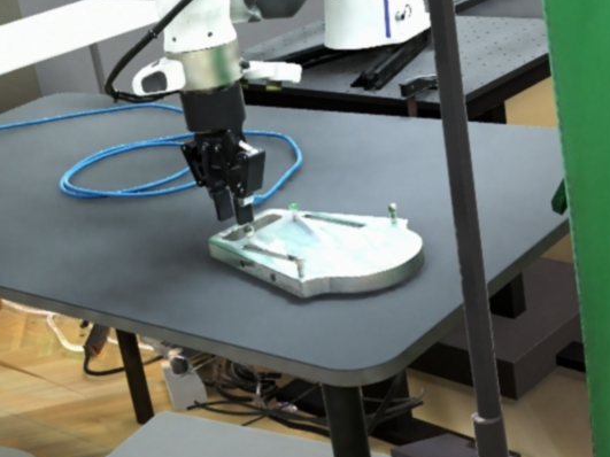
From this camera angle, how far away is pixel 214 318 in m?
1.327

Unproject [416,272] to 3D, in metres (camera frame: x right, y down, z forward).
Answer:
(0.125, 0.050, 1.345)

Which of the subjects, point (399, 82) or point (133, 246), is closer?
point (133, 246)

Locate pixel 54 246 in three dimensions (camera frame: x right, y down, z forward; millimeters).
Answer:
(-339, 24, 1619)

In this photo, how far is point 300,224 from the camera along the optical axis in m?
1.484

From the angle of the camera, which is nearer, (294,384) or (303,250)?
(303,250)

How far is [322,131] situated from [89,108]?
1.909ft

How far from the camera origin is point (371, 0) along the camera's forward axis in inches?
81.31

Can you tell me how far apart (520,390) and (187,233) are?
3.642 ft

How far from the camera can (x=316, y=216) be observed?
1.502 meters

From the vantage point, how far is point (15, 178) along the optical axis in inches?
76.14

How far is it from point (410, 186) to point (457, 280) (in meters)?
0.312

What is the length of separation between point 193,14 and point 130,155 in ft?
1.999

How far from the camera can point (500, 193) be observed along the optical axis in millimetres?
1528

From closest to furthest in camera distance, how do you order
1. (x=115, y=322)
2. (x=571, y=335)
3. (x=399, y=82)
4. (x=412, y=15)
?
(x=115, y=322) → (x=399, y=82) → (x=412, y=15) → (x=571, y=335)

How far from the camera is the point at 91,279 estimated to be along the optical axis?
1.489 meters

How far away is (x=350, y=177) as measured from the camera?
1.676m

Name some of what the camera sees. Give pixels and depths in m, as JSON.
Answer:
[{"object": "blue cable", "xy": [129, 194], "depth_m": 1.740}, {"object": "pale green slab", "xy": [350, 255], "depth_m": 1.368}]
